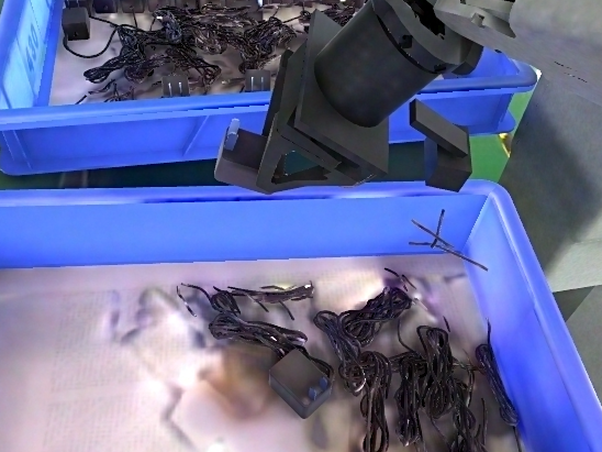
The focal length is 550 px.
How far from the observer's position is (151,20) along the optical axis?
2.820 feet

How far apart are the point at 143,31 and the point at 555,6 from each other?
712mm

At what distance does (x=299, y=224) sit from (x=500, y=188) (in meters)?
0.20

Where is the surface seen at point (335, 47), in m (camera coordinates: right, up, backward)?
(0.020, 0.101, -0.317)

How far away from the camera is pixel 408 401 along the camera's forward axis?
46.8cm

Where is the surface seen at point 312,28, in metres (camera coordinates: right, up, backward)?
(0.007, 0.124, -0.351)

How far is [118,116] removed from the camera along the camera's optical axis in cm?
58.4

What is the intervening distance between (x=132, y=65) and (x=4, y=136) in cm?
19.5

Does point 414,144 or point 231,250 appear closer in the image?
point 231,250

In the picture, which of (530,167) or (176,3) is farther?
(176,3)

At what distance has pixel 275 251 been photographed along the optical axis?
1.864 feet

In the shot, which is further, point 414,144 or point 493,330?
point 414,144

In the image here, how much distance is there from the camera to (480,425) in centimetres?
46.5

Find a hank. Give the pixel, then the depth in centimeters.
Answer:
(377,422), 45.9 centimeters

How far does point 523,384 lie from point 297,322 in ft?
0.68

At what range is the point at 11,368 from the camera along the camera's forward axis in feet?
1.57

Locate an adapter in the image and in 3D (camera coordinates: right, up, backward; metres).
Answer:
(247, 156), at (-0.038, 0.049, -0.395)

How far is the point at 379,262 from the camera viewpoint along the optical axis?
57.5cm

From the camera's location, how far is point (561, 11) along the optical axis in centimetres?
20.0
